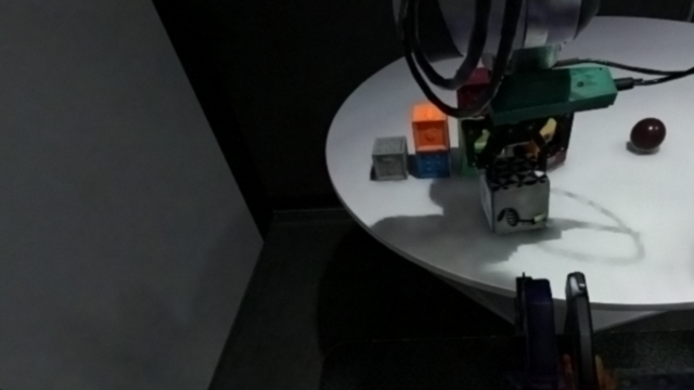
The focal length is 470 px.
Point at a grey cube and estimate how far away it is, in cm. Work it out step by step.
Position in the image: (385, 155)
Edge pixels: (389, 136), (392, 180)
Apparent size = sqrt((392 - 389)^2 + (180 - 136)^2) = 44 px
Actual size ≈ 7.7 cm
Depth = focal length * actual size / apparent size = 470 * 7.7 / 44 = 82.2 cm
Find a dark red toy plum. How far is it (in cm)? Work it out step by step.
Position in the image: (641, 133)
Edge pixels: (647, 118), (647, 150)
Apparent size = 150 - 118 = 32 px
Actual size ≈ 5.1 cm
Depth = focal length * actual size / apparent size = 470 * 5.1 / 32 = 74.9 cm
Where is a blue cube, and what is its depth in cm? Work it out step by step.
Position in the image: (435, 168)
Edge pixels: (416, 159), (451, 157)
Apparent size = sqrt((451 - 416)^2 + (159 - 157)^2) = 35 px
Actual size ≈ 5.7 cm
Depth = focal length * actual size / apparent size = 470 * 5.7 / 35 = 76.5 cm
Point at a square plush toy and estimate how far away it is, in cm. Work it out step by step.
Position in the image: (524, 204)
Edge pixels: (510, 157), (521, 229)
Apparent size = sqrt((521 - 510)^2 + (229 - 157)^2) = 73 px
Actual size ≈ 10.6 cm
Depth = focal length * actual size / apparent size = 470 * 10.6 / 73 = 68.2 cm
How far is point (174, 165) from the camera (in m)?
1.32
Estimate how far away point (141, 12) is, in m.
1.22
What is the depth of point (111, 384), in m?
1.04
